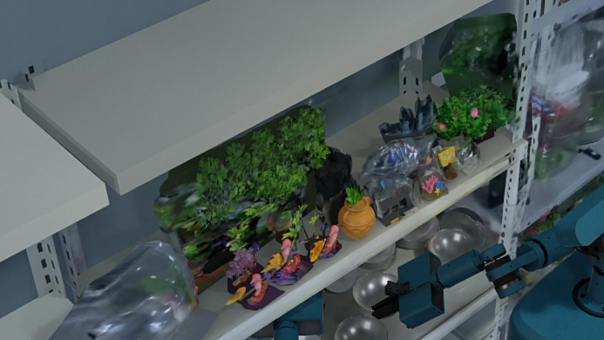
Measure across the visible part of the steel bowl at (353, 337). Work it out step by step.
True span ~ 11.4 cm
Edge pixels: (334, 339), (387, 339)
Span in the image = 387 - 334 = 53 px
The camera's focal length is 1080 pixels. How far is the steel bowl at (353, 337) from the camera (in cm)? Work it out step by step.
Distance = focal length * true span / span in the image = 1080 * 11.4 / 53 = 232.3 cm
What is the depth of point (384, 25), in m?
1.837
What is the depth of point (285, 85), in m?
1.704
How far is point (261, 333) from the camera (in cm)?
208.6
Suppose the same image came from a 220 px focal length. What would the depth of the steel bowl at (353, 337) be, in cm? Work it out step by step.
Distance = focal length * true span / span in the image = 220 * 11.4 / 53 = 47.3 cm
